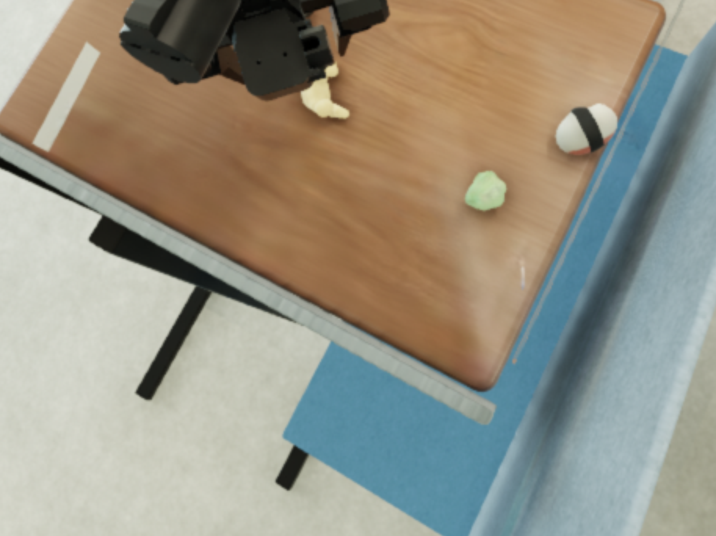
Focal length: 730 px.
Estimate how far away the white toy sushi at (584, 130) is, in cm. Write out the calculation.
Real size ~ 5.3 cm
Endpoints: (564, 151), (607, 107)
Size in pixels = sqrt((607 - 564)**2 + (151 - 107)**2) = 62 px
Distance = focal length * real size / size in pixels = 730 * 5.3 / 62 = 62.4 cm
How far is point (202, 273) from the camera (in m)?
0.598
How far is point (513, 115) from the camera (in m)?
0.696
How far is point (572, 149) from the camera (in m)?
0.654
